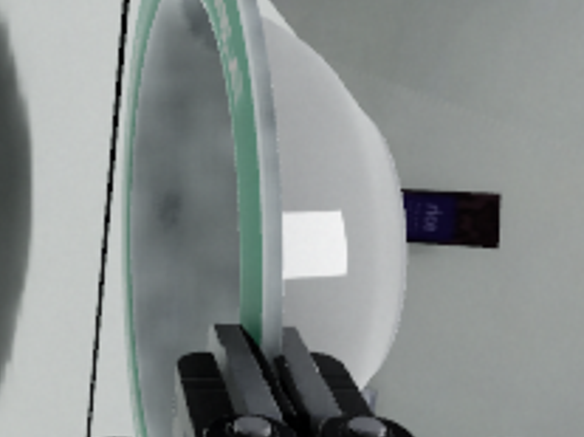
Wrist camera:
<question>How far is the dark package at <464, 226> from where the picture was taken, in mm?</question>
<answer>1745 millimetres</answer>
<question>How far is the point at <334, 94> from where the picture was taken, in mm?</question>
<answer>195 millimetres</answer>
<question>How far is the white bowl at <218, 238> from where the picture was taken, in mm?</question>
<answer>281 millimetres</answer>
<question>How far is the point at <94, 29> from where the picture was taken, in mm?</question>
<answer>349 millimetres</answer>
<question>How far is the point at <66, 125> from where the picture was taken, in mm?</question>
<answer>330 millimetres</answer>
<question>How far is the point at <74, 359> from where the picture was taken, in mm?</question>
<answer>361 millimetres</answer>
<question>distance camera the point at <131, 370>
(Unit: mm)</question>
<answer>281 millimetres</answer>
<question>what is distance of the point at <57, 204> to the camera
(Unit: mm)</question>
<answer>329 millimetres</answer>
